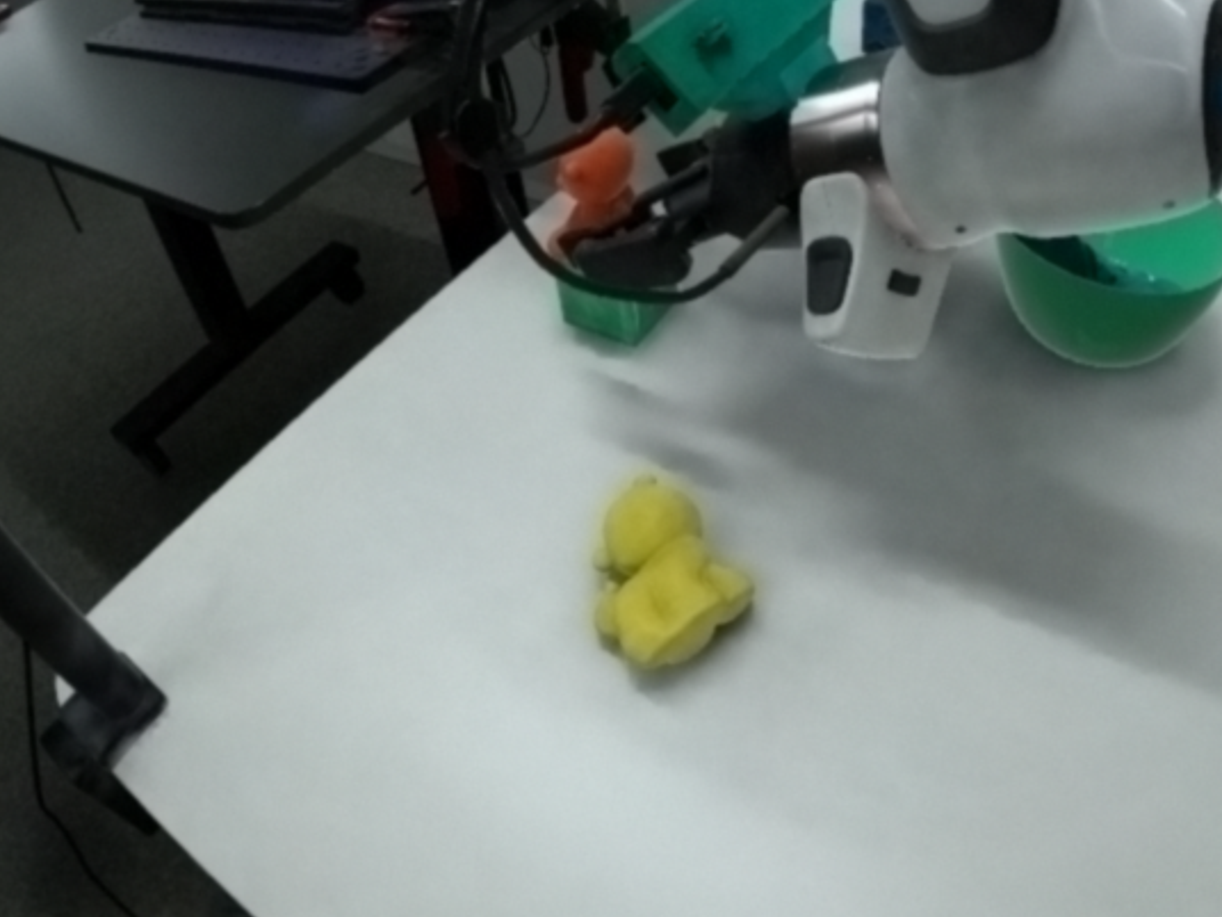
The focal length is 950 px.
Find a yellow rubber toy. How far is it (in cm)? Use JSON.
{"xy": [666, 626], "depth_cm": 38.9}
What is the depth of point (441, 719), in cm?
39.7
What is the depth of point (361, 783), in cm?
37.4
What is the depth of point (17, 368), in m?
1.670
